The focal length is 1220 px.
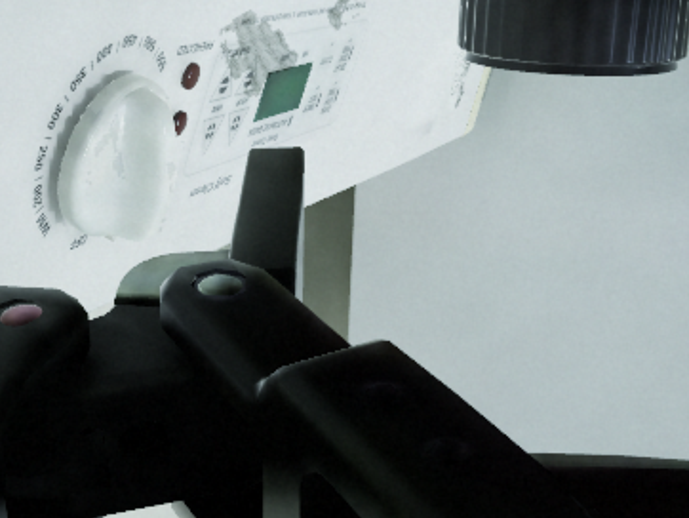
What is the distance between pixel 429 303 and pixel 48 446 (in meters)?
0.790

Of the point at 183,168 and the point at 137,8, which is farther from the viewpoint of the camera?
the point at 183,168

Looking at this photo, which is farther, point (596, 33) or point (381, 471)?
point (596, 33)

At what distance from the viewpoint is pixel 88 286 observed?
41.8 centimetres

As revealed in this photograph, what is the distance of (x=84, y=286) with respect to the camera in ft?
1.362

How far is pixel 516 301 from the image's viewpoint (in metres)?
0.872

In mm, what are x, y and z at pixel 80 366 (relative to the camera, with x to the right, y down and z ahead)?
(-24, 10, 112)

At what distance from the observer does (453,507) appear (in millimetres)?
82

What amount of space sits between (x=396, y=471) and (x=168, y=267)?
2.15 inches

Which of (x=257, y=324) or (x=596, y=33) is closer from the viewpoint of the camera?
(x=257, y=324)

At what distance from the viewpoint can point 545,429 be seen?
2.910 feet

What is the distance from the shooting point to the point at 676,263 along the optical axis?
0.822 m

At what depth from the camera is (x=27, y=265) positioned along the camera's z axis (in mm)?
373

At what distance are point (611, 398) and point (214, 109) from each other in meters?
0.500

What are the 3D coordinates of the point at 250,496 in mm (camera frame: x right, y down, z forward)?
(-10, 24, 125)

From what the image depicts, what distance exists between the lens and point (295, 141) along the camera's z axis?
0.543m

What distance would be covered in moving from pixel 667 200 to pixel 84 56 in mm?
546
